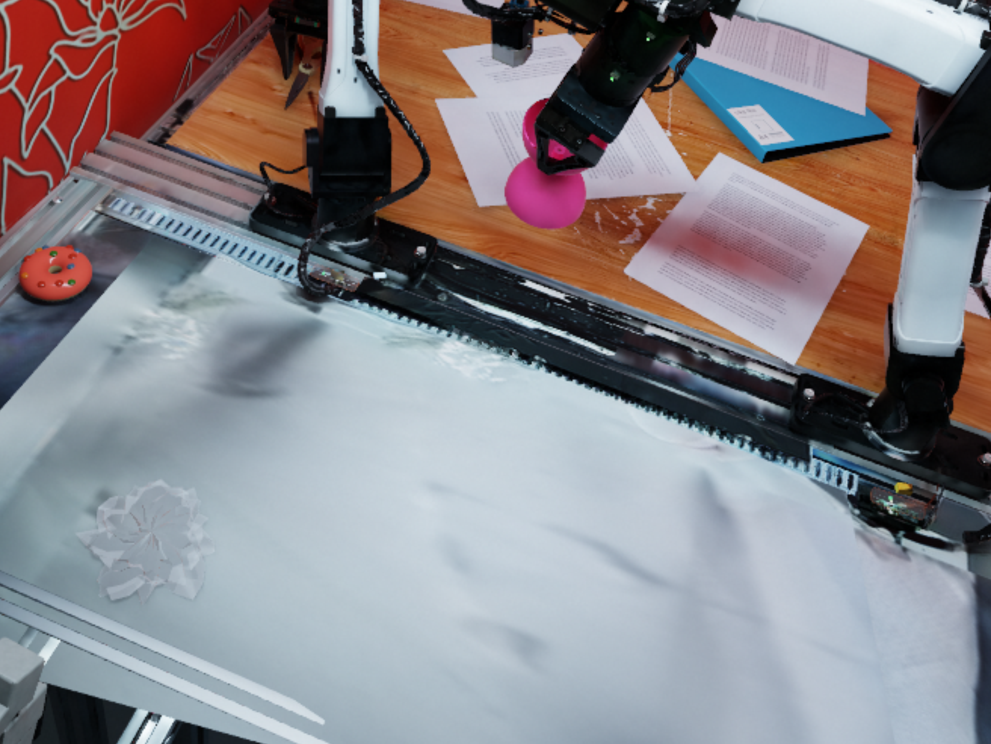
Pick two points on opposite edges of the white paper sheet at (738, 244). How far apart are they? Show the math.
Physical size ≈ 21.1 cm
Endpoints: (672, 208), (832, 296)
Size in pixels = √((832 - 672)² + (296 - 208)²) = 183 px
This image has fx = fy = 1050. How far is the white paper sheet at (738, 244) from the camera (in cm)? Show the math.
Depth = focal length · physical size / size in pixels = 1050 · 21.1 / 183 = 121.1 cm
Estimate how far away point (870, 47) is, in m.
0.803
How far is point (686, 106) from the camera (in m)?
1.475
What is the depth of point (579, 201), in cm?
105.5
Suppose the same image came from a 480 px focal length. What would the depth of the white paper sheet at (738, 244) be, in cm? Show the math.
Depth = focal length · physical size / size in pixels = 480 · 21.1 / 183 = 55.3 cm
